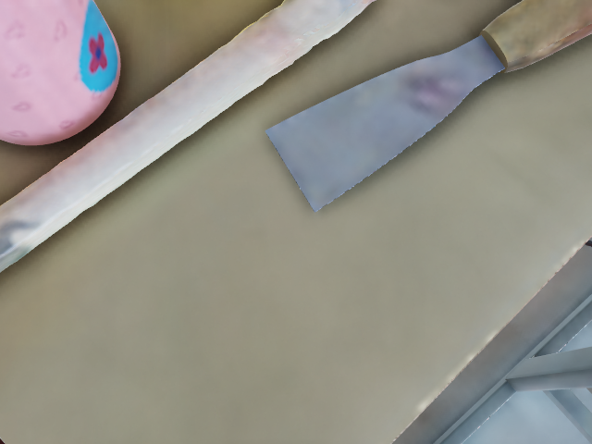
(1) the metal scraper at (429, 93) or the beige desk at (558, 370) nearer to camera
Solution: The metal scraper
(2) How far is pixel (1, 38) away from the beige desk at (558, 370)? A rough figure will do.
Solution: 0.65 m
(3) When you look at this photo, can you tell me which of the two, pixel (474, 51) or pixel (46, 64), is positioned farther away from the camera that took it?
Solution: Pixel (474, 51)
(4) how far away is pixel (474, 83) from the camera in this shot
A rough figure will do.
Solution: 0.28 m
(5) Which sits closer to the camera, pixel (18, 31) or pixel (479, 407), in this frame?
Solution: Pixel (18, 31)
(6) Measure the straight-line distance from the metal scraper at (429, 93) to pixel (18, 31). A rough figure will do.
Solution: 0.15 m
(7) Checking: how far is pixel (1, 38) from my camera right now? A rough figure will do.
Solution: 0.21 m
(8) From this vantage point, how far off is pixel (81, 159)? A rough figure will do.
Solution: 0.26 m
